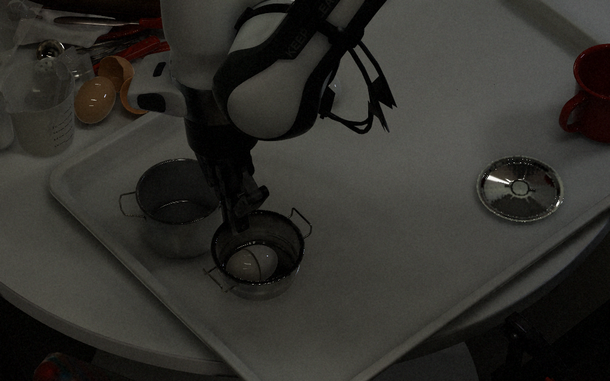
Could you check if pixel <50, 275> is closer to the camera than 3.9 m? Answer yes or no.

Yes.

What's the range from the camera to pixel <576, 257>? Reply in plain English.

Somewhere near 2.13 m.

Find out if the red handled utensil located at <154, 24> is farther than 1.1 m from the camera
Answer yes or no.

Yes.

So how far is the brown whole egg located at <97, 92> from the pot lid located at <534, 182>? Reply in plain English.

Somewhere around 0.52 m.

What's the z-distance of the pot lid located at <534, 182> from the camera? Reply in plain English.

2.19 m.

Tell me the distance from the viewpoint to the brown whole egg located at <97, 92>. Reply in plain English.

The brown whole egg located at <97, 92> sits about 2.24 m away.

